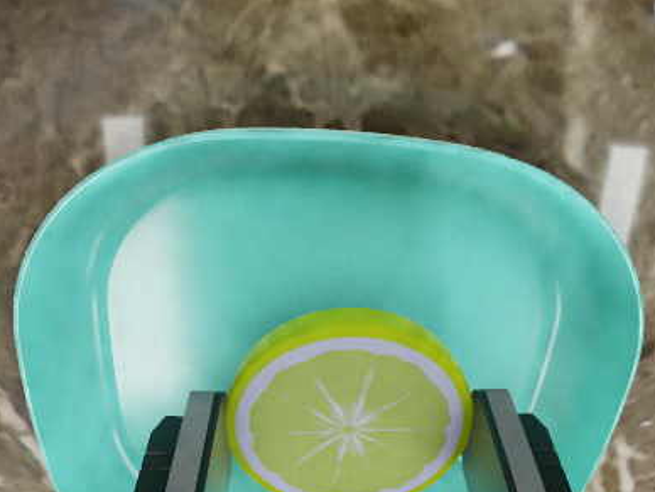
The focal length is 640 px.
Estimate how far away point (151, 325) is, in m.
0.146
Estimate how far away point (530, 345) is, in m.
0.149
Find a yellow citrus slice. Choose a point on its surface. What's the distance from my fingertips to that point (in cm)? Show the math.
Where the fingertips would meet: at (349, 436), depth ≈ 13.1 cm
Yellow citrus slice: at (367, 445), depth ≈ 13.3 cm
Ahead = object depth - fingertip depth = 13.3 - 13.1 = 0.2 cm
Right of the fingertips ≈ 0.4 cm
Down from the fingertips ≈ 0.3 cm
Straight-line distance = √(ahead² + right² + down²) = √(0.2² + 0.4² + 0.3²) = 0.5 cm
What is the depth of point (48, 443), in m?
0.141
